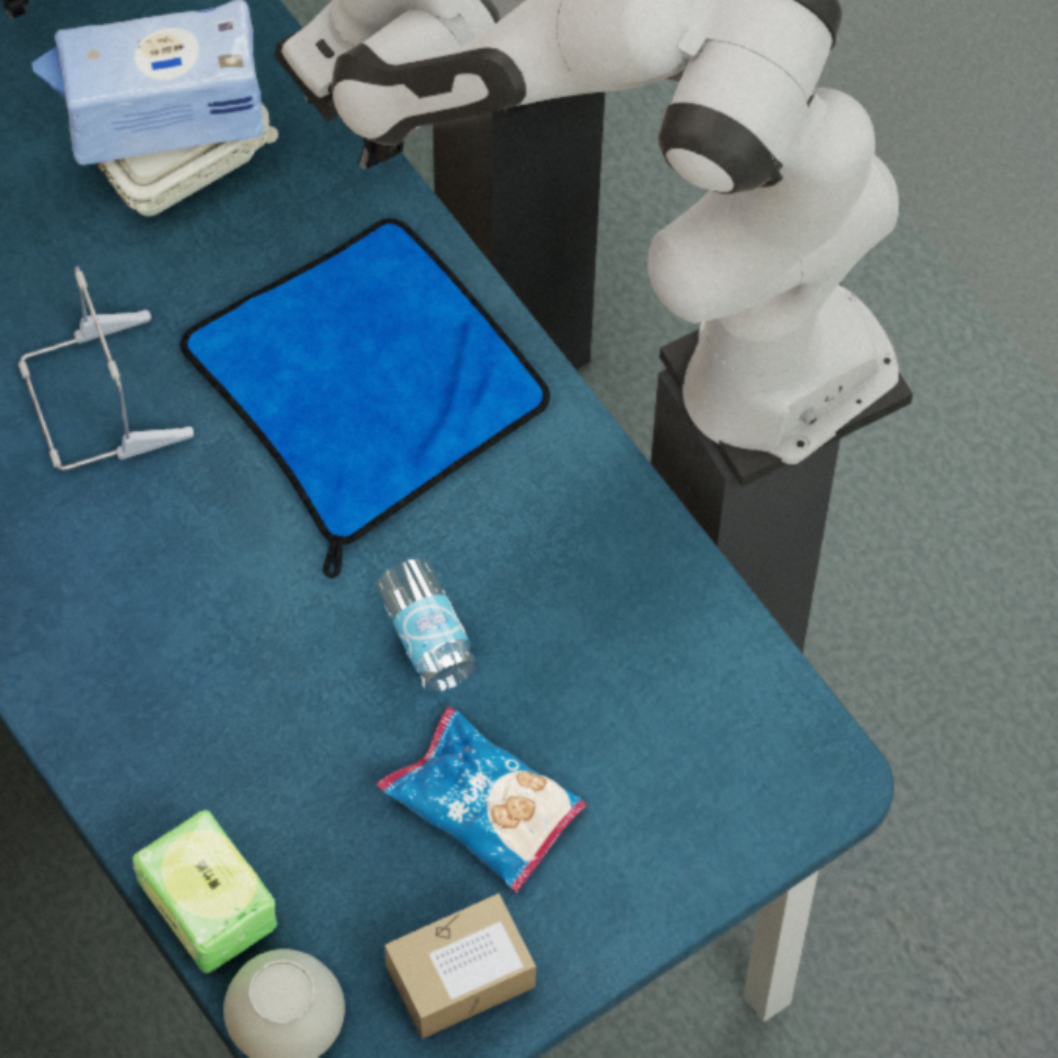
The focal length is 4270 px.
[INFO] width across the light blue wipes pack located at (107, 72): 0.19 m
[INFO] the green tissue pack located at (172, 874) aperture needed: 0.10 m
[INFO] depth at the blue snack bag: 4.17 m
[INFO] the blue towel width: 0.28 m
